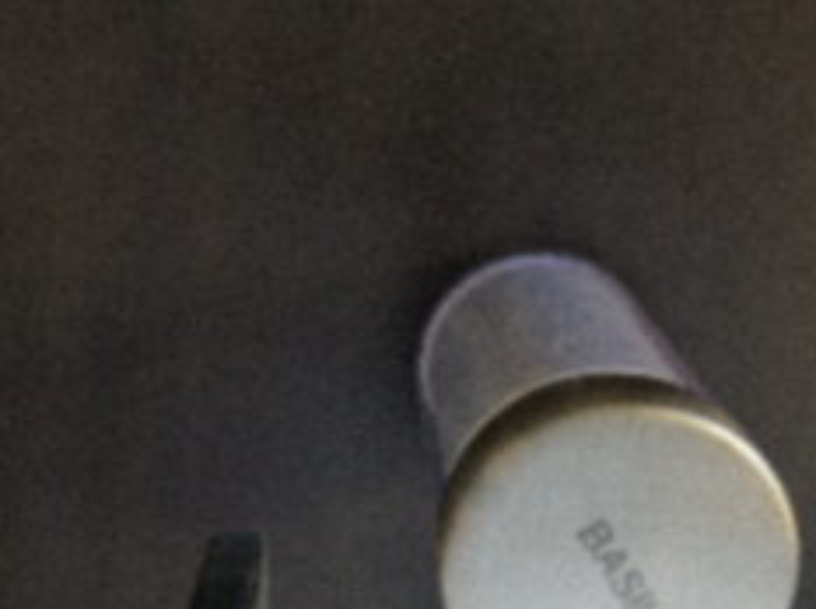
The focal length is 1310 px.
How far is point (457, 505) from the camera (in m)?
0.162
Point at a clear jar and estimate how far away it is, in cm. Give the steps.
Position in the image: (530, 299)
Edge pixels: (420, 406), (647, 317)
Size in pixels = √((647 - 420)² + (406 - 317)²) = 244 px
Physical size ≈ 3.8 cm
Depth = focal length × physical size / size in pixels = 1310 × 3.8 / 244 = 20.4 cm
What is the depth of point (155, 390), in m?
0.254
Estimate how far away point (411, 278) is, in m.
0.246
